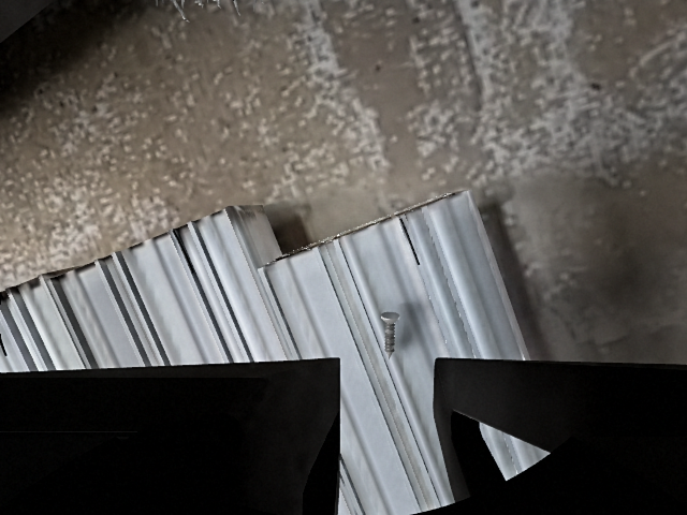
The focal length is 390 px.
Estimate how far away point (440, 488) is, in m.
0.17
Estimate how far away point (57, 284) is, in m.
0.17
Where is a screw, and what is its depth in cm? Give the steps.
Location: (390, 327)
Edge pixels: (390, 312), (390, 357)
Span in the image = 357 - 312 = 45 px
True span ≈ 1.9 cm
Depth = focal length · true span / span in the image = 390 · 1.9 / 45 = 16.5 cm
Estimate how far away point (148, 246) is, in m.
0.17
